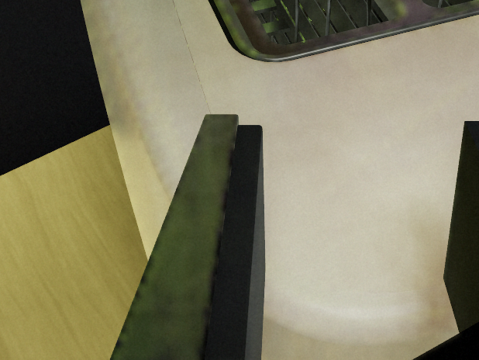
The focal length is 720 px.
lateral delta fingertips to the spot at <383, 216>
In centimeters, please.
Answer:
0.7 cm right
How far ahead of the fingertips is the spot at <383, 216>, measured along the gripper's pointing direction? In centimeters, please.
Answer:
2.1 cm
